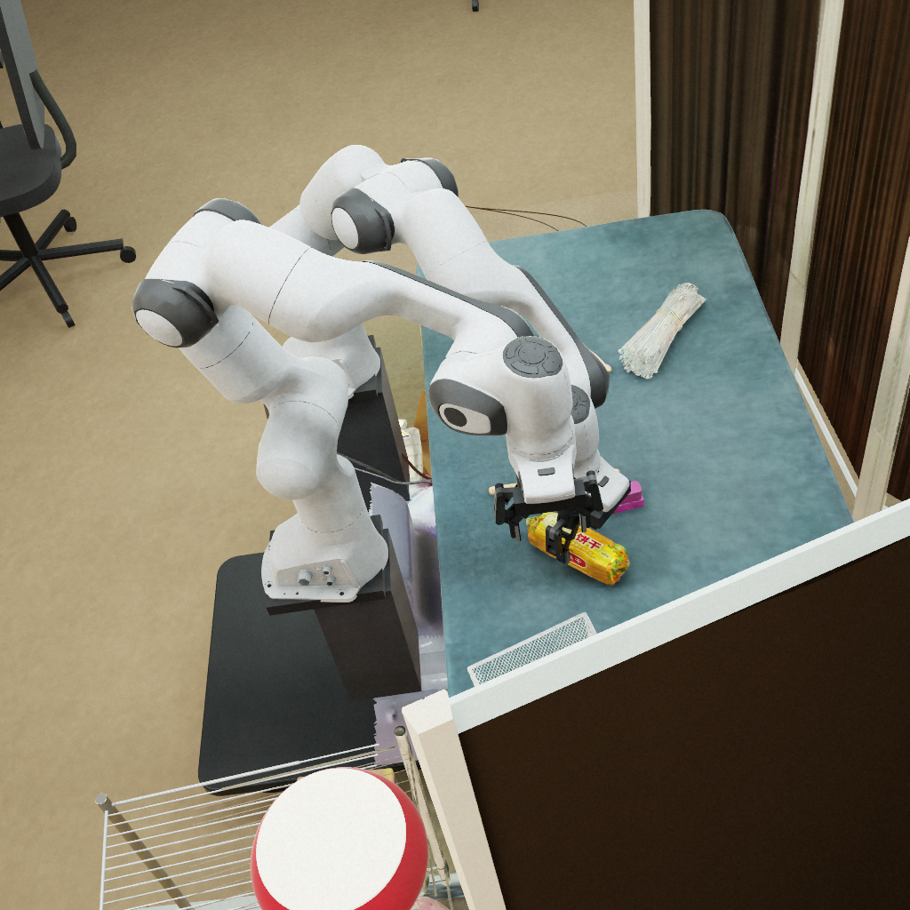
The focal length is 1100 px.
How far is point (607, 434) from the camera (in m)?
2.069
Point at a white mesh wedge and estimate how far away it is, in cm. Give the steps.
Position in the image: (587, 626)
Endpoints: (470, 675), (590, 622)
Span in pixels = sqrt((590 - 470)**2 + (675 - 622)**2) = 131 px
True span ~ 20.0 cm
Depth = focal length * true span / span in pixels = 1100 * 20.0 / 131 = 167.9 cm
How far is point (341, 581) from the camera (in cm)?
187.0
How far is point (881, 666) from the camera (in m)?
0.733
